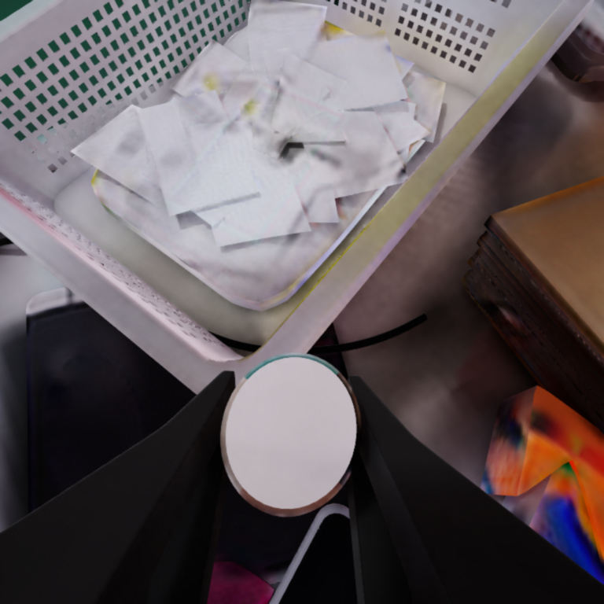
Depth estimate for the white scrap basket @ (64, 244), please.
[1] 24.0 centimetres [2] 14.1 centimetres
1
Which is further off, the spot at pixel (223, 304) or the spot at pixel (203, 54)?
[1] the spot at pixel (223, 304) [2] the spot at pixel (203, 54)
2
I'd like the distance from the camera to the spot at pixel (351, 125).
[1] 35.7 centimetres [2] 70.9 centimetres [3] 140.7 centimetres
1
